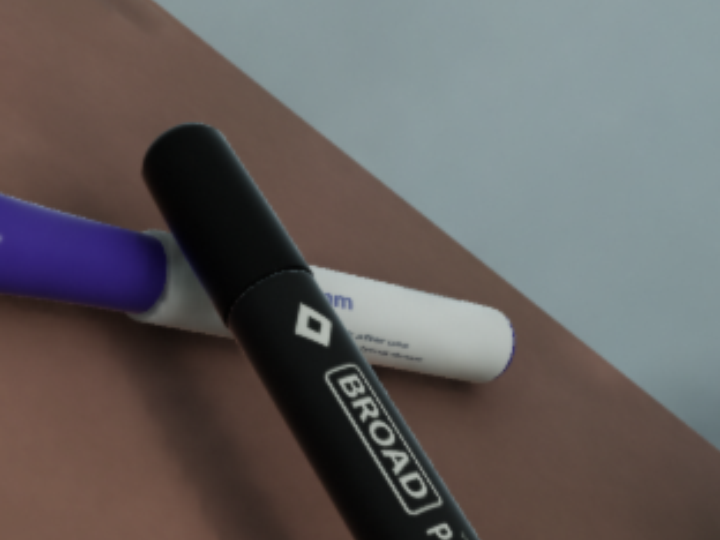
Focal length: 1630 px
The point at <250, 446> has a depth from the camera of 28 centimeters.
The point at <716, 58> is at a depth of 62 centimeters.
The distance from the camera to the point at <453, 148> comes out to 65 centimeters.
